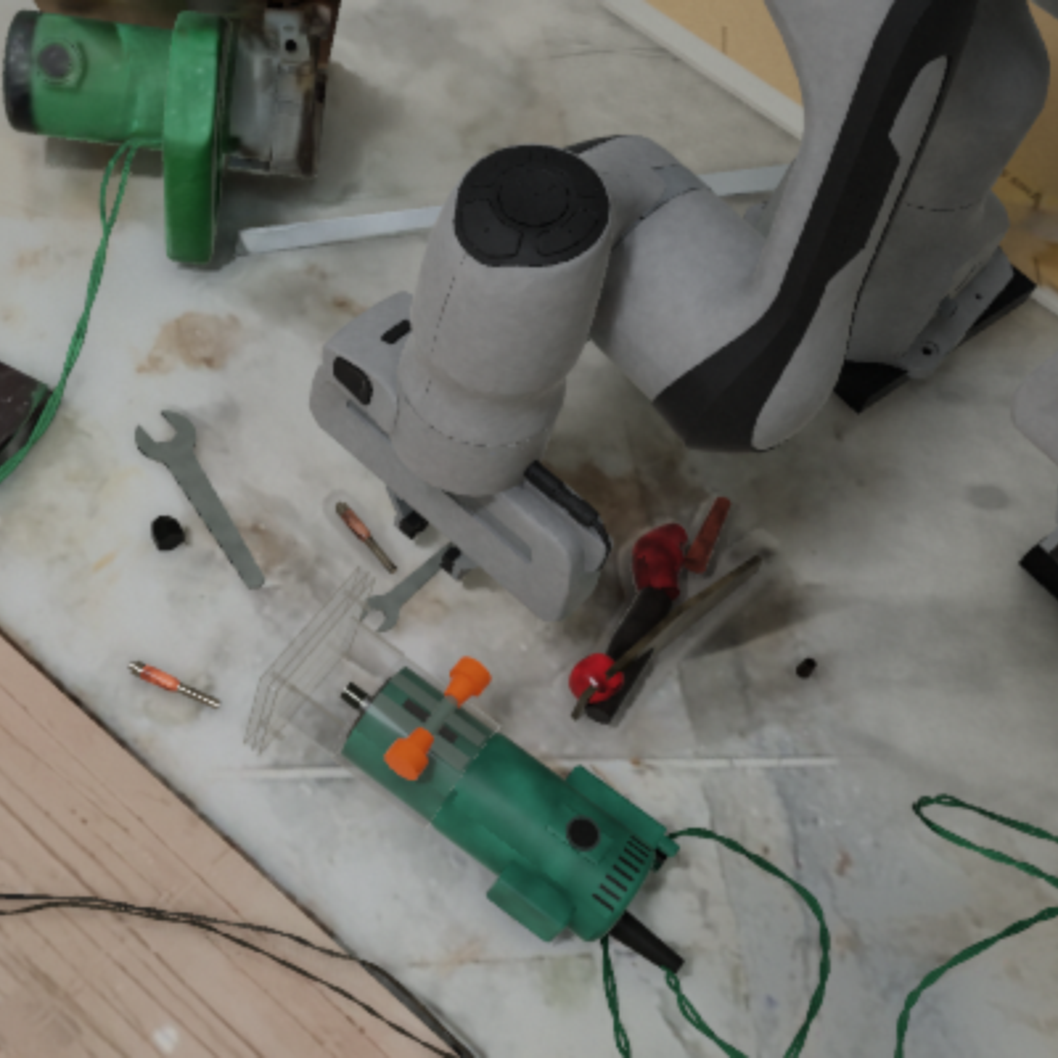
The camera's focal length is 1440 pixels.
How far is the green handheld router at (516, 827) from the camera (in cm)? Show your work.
Actual size ≈ 26.9 cm
Endpoints: (288, 643), (682, 962)
Apparent size = √((682 - 288)² + (962 - 643)²) = 507 px
Distance from the camera = focal length · actual size / apparent size = 1440 · 26.9 / 507 = 76.4 cm
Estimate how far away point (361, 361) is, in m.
0.768
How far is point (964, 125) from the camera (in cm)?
87.4
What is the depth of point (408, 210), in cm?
107.7
